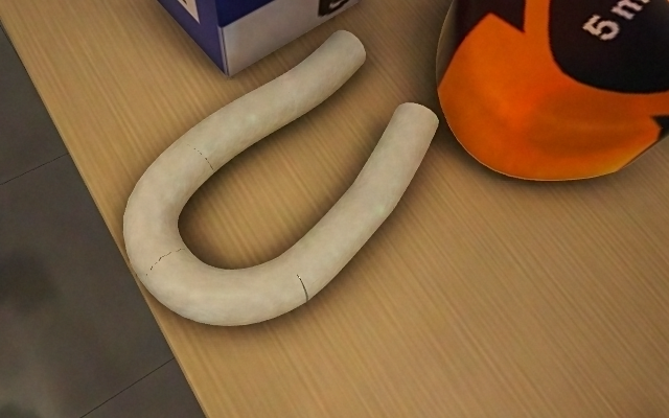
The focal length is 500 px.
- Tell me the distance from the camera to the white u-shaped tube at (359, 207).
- 161mm.
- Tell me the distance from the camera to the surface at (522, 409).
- 161mm.
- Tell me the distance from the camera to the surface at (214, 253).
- 169mm.
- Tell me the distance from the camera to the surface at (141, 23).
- 204mm.
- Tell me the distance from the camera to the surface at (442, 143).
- 198mm.
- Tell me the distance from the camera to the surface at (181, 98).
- 192mm.
